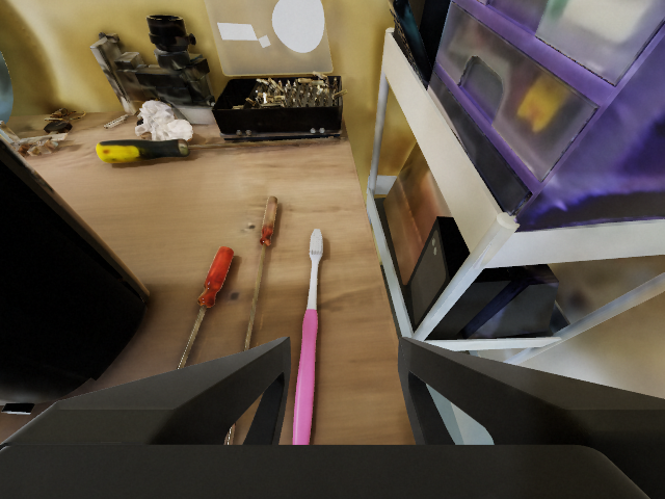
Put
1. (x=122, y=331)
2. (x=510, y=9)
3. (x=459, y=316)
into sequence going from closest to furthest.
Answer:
(x=510, y=9)
(x=122, y=331)
(x=459, y=316)

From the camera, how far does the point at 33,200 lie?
0.17 meters

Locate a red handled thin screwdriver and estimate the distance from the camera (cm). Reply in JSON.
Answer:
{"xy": [217, 277], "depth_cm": 23.5}

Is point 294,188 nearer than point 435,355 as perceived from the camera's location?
No

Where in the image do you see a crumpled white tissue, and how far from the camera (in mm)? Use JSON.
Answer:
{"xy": [154, 114], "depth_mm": 368}

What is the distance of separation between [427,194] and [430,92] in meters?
0.18

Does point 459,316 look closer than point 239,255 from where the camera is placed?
No

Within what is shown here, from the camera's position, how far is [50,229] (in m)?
0.15

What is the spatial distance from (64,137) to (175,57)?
0.614ft

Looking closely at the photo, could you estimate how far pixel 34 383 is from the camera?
0.16 meters

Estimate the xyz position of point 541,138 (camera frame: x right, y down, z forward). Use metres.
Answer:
(0.117, -0.062, 0.155)

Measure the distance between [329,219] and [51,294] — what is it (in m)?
0.21

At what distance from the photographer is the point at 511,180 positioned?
18.1 cm

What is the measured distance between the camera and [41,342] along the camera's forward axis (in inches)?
6.02

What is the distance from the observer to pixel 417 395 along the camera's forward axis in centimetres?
9.1

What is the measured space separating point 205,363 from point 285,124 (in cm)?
36.1

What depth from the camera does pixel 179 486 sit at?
2.7 cm

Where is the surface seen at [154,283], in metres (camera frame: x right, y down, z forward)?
(-0.160, 0.030, 0.248)

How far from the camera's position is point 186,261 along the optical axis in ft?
0.86
